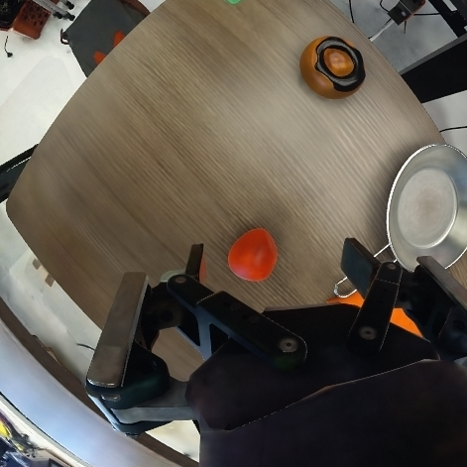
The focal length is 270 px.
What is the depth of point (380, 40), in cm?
80.4
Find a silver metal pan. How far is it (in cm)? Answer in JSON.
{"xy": [436, 191], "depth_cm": 23.0}
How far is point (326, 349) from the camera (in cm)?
7.2
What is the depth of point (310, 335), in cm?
7.9
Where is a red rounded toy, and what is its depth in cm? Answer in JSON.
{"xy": [245, 256], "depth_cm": 21.9}
